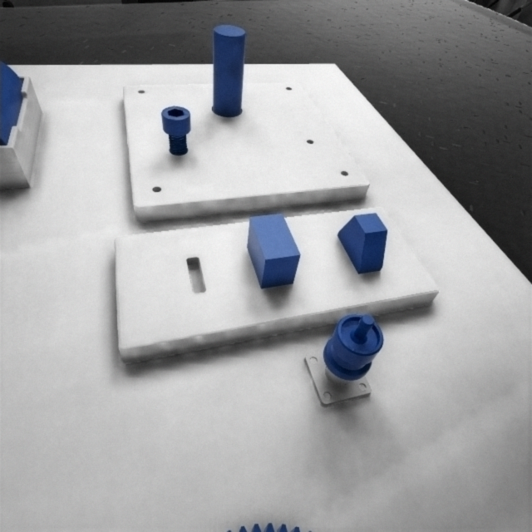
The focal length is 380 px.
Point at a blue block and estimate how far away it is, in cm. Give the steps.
Location: (369, 258)
Edge pixels: (353, 216), (381, 267)
Apparent size = sqrt((381 - 353)^2 + (267 - 216)^2) = 58 px
True size ≈ 2.2 cm
Distance = focal length * true size / apparent size = 380 * 2.2 / 58 = 14.4 cm
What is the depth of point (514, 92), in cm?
31.3
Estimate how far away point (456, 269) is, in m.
0.165
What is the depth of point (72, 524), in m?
0.094
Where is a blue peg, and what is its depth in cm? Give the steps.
Location: (233, 56)
Edge pixels: (212, 71), (243, 71)
Apparent size = 243 - 212 = 31 px
True size ≈ 1.6 cm
Distance = focal length * true size / apparent size = 380 * 1.6 / 31 = 19.6 cm
